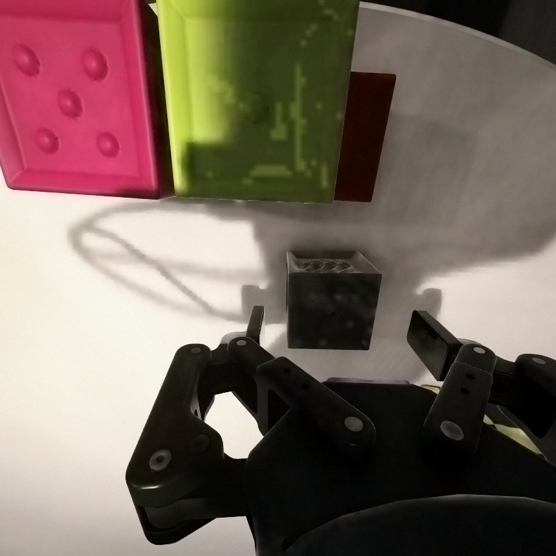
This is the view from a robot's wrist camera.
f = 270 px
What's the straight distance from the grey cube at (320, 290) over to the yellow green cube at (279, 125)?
3.9 inches
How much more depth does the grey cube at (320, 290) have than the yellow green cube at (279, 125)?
3.1 inches
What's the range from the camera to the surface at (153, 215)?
7.9 inches
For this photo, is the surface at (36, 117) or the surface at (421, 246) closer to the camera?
the surface at (36, 117)
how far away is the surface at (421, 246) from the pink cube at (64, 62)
8.4 inches
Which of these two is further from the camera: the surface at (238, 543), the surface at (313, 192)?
the surface at (238, 543)
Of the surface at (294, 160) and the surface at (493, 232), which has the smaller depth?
the surface at (294, 160)
